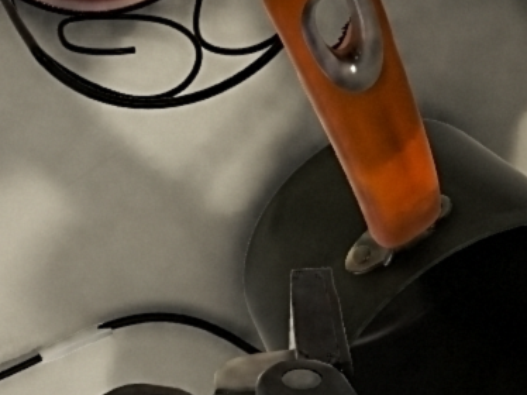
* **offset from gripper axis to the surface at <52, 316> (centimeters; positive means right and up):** [-12.1, -12.8]
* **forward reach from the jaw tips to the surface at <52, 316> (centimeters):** 27.8
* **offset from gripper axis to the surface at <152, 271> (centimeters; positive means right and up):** [-7.4, -11.1]
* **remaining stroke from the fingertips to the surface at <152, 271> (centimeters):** 29.3
